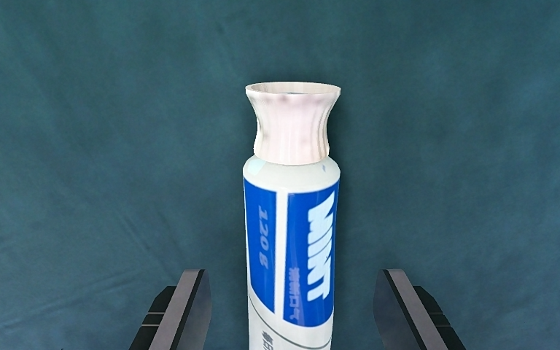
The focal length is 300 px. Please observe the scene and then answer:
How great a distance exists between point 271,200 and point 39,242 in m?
0.125

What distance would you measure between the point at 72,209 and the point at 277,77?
0.360 ft

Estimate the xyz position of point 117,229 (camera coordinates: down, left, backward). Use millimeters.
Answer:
(26, 76, -140)

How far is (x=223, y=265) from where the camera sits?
15.0 centimetres

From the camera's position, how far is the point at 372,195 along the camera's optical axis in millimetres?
134

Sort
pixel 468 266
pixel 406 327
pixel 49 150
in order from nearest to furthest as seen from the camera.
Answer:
1. pixel 406 327
2. pixel 49 150
3. pixel 468 266

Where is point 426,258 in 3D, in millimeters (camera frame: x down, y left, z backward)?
(42, -73, -149)

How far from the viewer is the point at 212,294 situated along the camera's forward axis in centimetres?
15.7

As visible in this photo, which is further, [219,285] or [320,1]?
[219,285]

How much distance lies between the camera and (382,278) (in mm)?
97

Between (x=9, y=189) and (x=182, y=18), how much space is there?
4.26 inches

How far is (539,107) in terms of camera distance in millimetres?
118

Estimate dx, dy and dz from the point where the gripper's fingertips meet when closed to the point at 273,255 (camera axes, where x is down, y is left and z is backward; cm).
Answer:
(-1.2, 0.7, -0.3)

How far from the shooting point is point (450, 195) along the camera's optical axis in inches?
5.28

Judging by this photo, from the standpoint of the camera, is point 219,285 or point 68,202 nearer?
point 68,202

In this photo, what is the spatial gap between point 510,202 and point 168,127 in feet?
0.506

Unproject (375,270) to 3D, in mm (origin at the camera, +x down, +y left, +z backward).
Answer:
(49, -49, -152)

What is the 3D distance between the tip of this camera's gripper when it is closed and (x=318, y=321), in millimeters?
27

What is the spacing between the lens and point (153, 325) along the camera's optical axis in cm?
8.3

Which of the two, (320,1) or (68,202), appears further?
(68,202)

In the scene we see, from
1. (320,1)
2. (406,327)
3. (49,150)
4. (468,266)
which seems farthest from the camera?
(468,266)

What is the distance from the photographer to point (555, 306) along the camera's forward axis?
0.163m

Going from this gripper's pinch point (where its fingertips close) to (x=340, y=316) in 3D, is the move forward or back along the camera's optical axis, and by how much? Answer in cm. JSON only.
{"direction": "forward", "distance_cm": 6.3}

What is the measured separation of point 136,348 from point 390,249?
11.5cm

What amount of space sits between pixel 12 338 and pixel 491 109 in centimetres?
27.1

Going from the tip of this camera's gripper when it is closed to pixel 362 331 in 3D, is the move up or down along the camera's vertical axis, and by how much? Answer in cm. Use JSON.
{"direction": "down", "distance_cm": 4.8}

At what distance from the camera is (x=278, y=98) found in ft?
0.276
